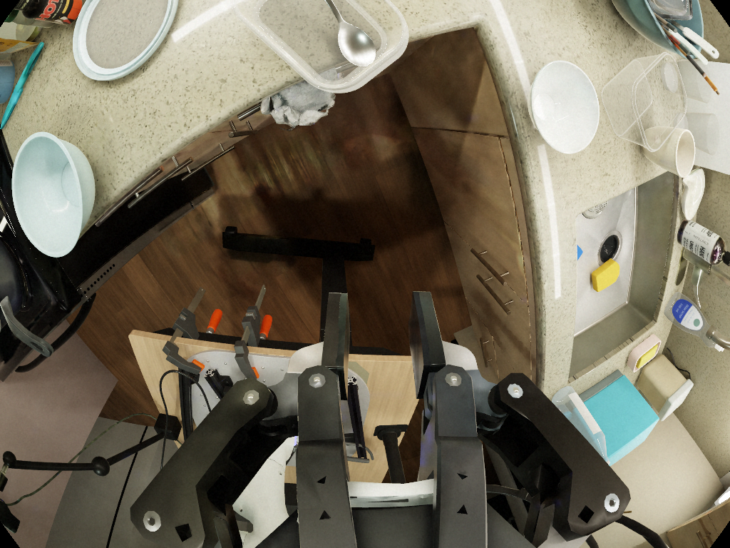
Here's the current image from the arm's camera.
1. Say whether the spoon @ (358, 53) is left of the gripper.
yes
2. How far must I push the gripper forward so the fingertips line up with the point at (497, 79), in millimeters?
Something like 337 mm.
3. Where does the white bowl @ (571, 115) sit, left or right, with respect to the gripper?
Hmm, right.
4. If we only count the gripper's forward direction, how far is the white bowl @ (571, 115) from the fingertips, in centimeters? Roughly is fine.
31 cm in the pointing direction.
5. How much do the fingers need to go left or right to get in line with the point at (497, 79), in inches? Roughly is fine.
About 7 in to the right.
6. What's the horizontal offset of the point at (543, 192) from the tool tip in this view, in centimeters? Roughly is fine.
Roughly 27 cm to the right.
